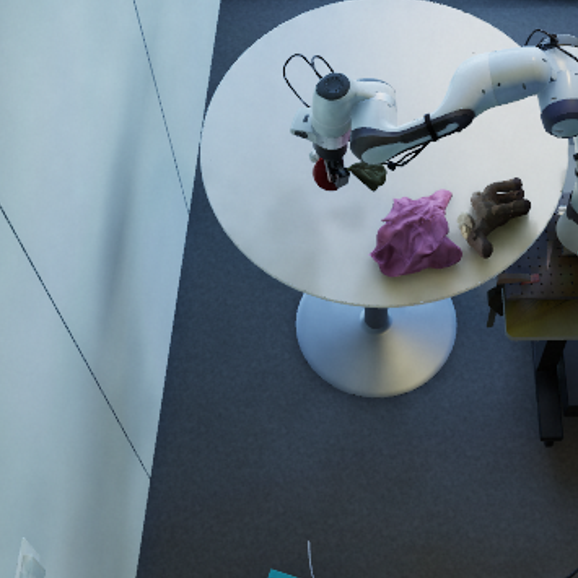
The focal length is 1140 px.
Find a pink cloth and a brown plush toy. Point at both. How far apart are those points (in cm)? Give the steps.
Pink cloth: at (401, 243), depth ≈ 268.5 cm
Brown plush toy: at (484, 205), depth ≈ 271.6 cm
Offset in the image plane ≈ 22.1 cm
Depth offset = 271.6 − 268.5 = 3.1 cm
Distance = √(offset in the image plane² + depth offset²) = √(22.1² + 3.1²) = 22.3 cm
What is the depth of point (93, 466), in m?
2.95
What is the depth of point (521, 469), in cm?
362.2
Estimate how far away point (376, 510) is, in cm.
360.3
